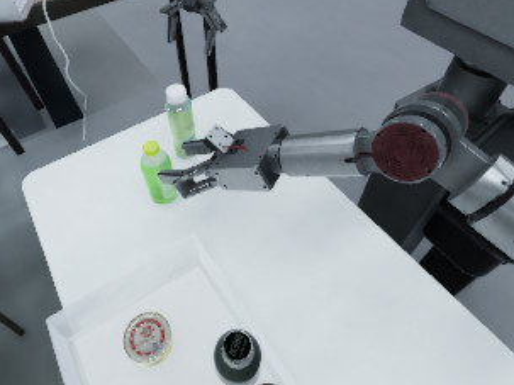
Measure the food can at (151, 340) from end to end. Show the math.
Real size: about 7.8 cm
Edge pixels: (123, 340), (173, 340)
Size in pixels = 173 - 123 = 50 px
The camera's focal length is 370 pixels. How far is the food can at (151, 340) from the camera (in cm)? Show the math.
Depth = focal length * real size / size in pixels = 370 * 7.8 / 50 = 57.7 cm
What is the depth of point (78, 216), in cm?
76.5
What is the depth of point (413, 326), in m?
0.590
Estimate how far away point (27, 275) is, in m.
1.534
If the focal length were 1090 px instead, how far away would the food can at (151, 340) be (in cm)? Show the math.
Depth = focal length * real size / size in pixels = 1090 * 7.8 / 50 = 170.0 cm
